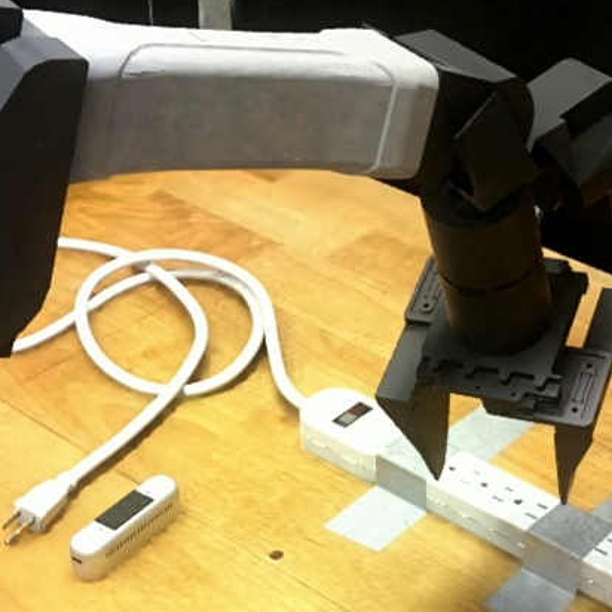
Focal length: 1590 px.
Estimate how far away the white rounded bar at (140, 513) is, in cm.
104.1
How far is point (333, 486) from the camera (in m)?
1.13
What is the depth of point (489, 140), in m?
0.75
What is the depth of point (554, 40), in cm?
136.9
